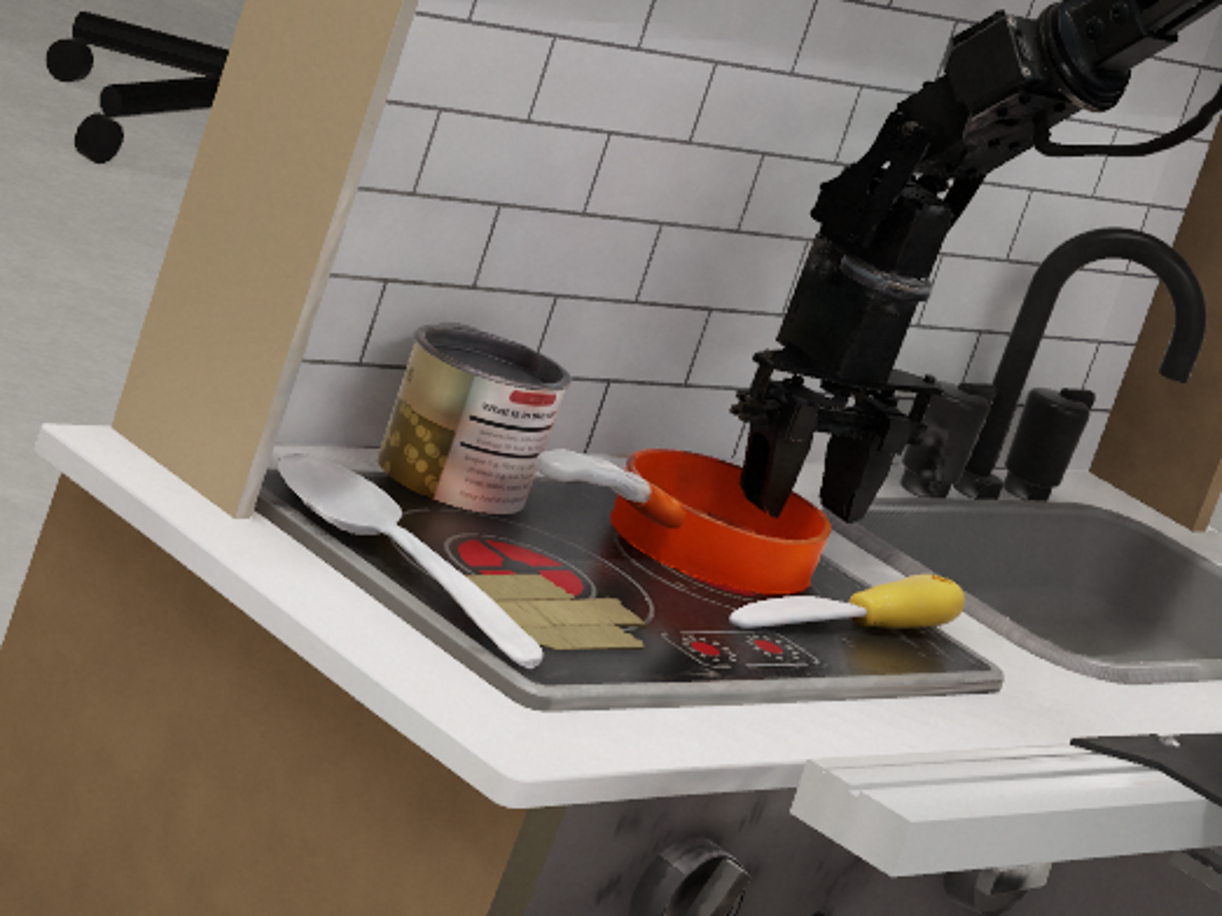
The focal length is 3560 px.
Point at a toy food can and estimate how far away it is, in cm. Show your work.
Pixel: (482, 459)
Edges: (397, 395), (546, 444)
Apparent size = √((546 - 397)² + (444 - 395)²) = 157 px
True size ≈ 6.2 cm
Depth = focal length × true size / apparent size = 3560 × 6.2 / 157 = 140.6 cm
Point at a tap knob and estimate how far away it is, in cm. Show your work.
Pixel: (1057, 438)
Edges: (1032, 483), (1064, 388)
Apparent size = √((1064 - 1032)² + (483 - 388)²) = 100 px
True size ≈ 4.9 cm
Depth = focal length × true size / apparent size = 3560 × 4.9 / 100 = 174.4 cm
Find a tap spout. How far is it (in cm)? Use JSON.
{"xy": [984, 461], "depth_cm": 171.2}
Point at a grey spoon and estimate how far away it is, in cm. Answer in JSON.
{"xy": [346, 491], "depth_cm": 136.1}
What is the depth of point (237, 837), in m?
1.29
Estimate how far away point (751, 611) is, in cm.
139.9
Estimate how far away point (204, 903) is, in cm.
129.8
